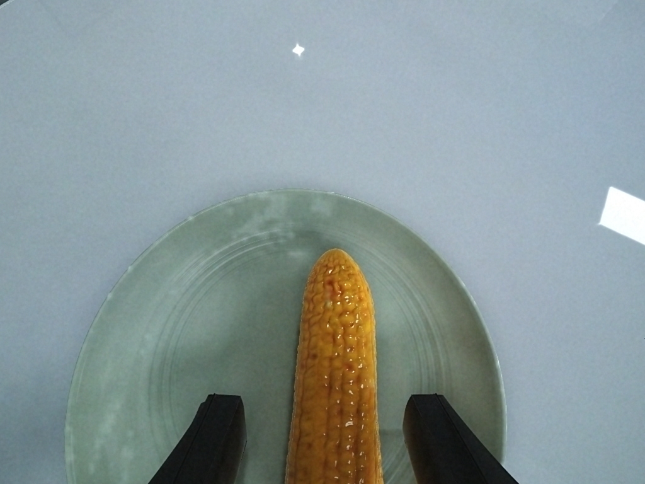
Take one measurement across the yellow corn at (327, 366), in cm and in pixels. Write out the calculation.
True size ~ 3.3 cm
Endpoints: (296, 366), (376, 366)
Apparent size = 376 - 296 = 80 px
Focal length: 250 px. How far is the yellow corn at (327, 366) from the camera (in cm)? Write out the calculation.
Depth = focal length * true size / apparent size = 250 * 3.3 / 80 = 10.3 cm
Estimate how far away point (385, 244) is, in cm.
15.1
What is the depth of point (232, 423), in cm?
8.9
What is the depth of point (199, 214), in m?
0.142
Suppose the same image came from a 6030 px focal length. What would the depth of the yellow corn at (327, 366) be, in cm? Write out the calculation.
Depth = focal length * true size / apparent size = 6030 * 3.3 / 80 = 248.7 cm
